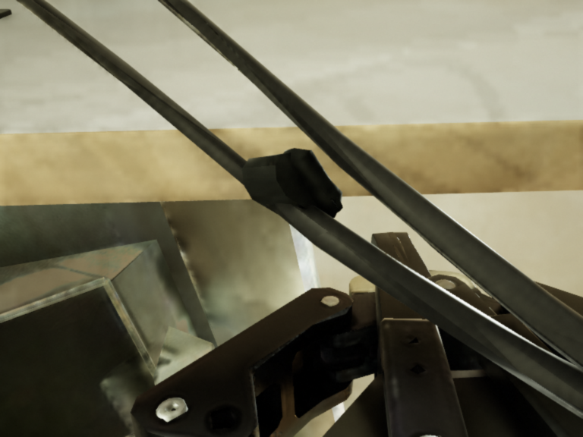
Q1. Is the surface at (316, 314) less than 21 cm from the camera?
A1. Yep.

